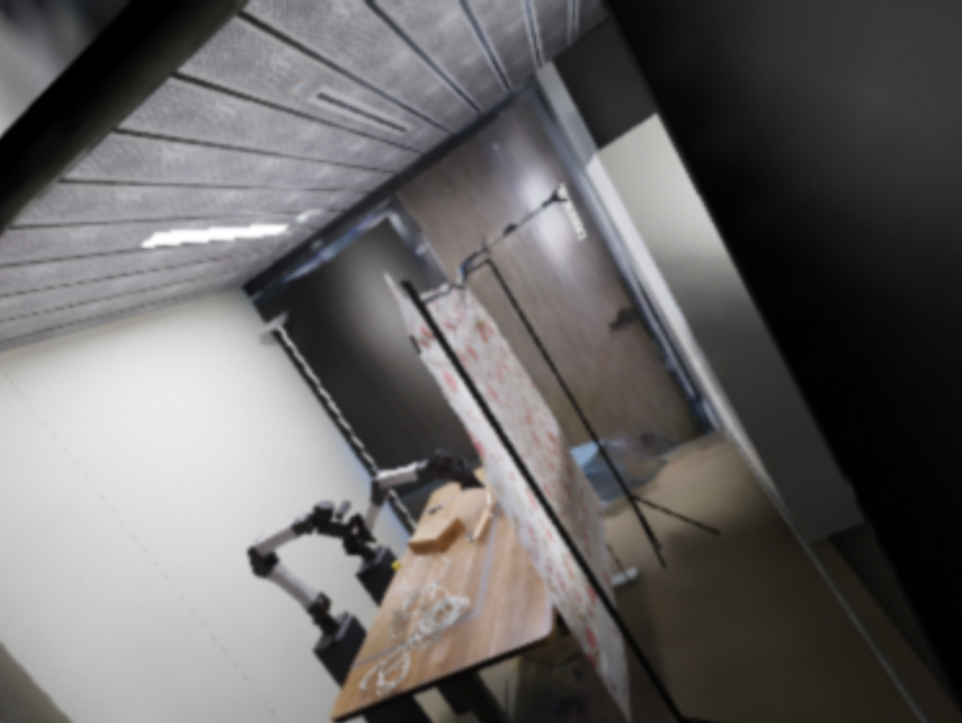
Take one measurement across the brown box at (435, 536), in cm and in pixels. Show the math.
True span ~ 22.3 cm
Edge pixels: (417, 555), (456, 516)
Span in the image = sqrt((456 - 417)**2 + (555 - 516)**2) = 55 px
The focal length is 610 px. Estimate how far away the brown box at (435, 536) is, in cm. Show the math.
Distance from the camera = focal length * true span / span in the image = 610 * 22.3 / 55 = 247.3 cm
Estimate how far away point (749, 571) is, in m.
2.642
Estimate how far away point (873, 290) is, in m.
1.101
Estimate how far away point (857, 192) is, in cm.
105.7
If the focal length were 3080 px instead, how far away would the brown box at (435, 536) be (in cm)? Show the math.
Distance from the camera = focal length * true span / span in the image = 3080 * 22.3 / 55 = 1248.8 cm
